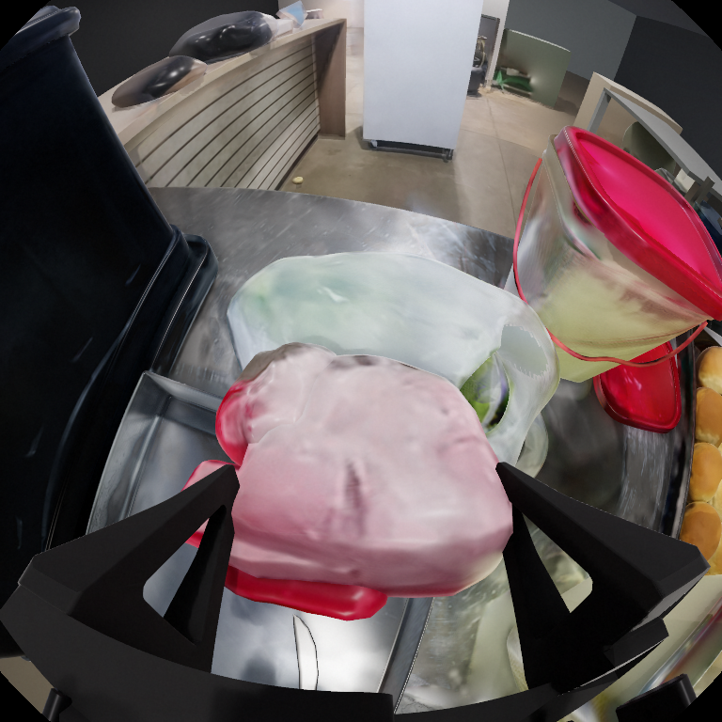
> What's the depth to the pink packaged meat at (324,450)?
(A) 21 millimetres
(B) 68 millimetres
(C) 38 millimetres
(D) 122 millimetres
(D) 122 millimetres
> What's the depth to point (697,274)?
(A) 123 millimetres
(B) 177 millimetres
(A) 123 millimetres
> What's the depth to point (65,412)?
(A) 203 millimetres
(B) 125 millimetres
(A) 203 millimetres
